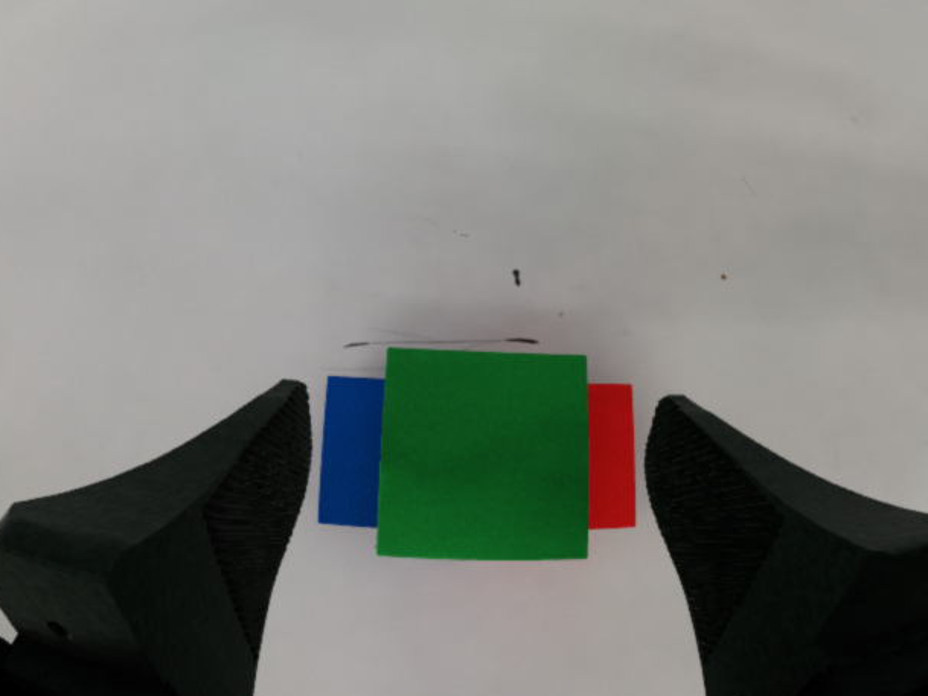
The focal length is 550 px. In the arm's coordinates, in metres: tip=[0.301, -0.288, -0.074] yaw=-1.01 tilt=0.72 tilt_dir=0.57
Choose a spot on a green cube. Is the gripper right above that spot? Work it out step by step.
Green cube: at (473, 430)
Where the gripper would land: (480, 442)
Gap right in the image ≈ -0.001 m
Gap up in the image ≈ 0.003 m
Image right, in the arm's axes = (cos(yaw), sin(yaw)) = (cos(-1.01), sin(-1.01)) = (0.532, -0.847)
Image up, in the arm's axes = (-sin(yaw), cos(yaw)) = (0.847, 0.532)
Move = gap right × image right + gap up × image up = -0.001 × (0.532, -0.847) + 0.003 × (0.847, 0.532) = (0.002, 0.002) m
Target = tip + move = (0.301, -0.288) + (0.002, 0.002) = (0.303, -0.286) m
Length of the move = √(0.002² + 0.002²) = 0.003 m
Lined up (within 0.02 m)? 0.003 < 0.02, so yes
